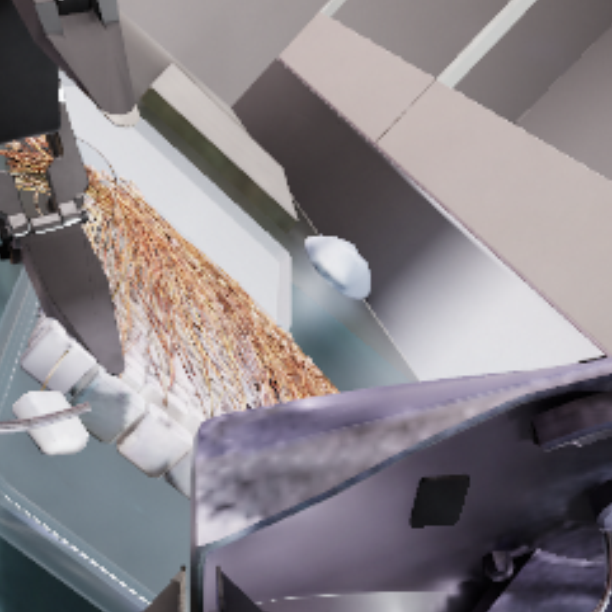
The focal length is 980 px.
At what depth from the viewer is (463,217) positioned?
1.712m

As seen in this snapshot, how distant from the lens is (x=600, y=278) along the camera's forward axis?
1380 mm

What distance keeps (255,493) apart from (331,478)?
1.2 centimetres

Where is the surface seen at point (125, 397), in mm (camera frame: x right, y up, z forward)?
(-90, -45, 485)

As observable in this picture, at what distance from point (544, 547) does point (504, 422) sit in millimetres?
43

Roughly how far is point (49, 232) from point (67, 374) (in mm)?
196

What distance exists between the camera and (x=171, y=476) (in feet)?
1.698

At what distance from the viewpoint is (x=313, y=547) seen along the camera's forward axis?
0.193 m

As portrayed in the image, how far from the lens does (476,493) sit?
7.45 inches

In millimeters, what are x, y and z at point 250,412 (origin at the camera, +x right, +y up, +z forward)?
(-9, -17, 160)

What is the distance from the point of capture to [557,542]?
0.204 metres

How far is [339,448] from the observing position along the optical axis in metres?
0.148

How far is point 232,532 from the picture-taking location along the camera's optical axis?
14.3 cm

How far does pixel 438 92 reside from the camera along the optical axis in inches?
81.16

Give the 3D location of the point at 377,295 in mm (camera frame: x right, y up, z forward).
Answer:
(122, 21, 1758)
